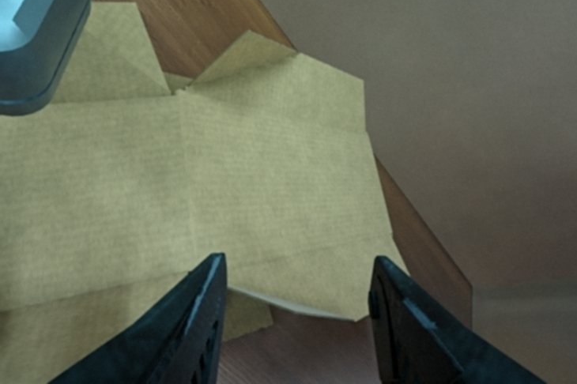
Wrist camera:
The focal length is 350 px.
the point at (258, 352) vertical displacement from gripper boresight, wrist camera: Down 23.0 centimetres.
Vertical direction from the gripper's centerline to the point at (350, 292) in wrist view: Down.
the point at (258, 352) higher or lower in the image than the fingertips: Lower.
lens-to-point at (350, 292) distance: 27.7 centimetres.
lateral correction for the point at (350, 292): Right.
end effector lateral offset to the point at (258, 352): Left 3.9 centimetres.
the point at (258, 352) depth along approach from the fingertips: 13.8 centimetres.
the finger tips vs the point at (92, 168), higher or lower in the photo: Lower.
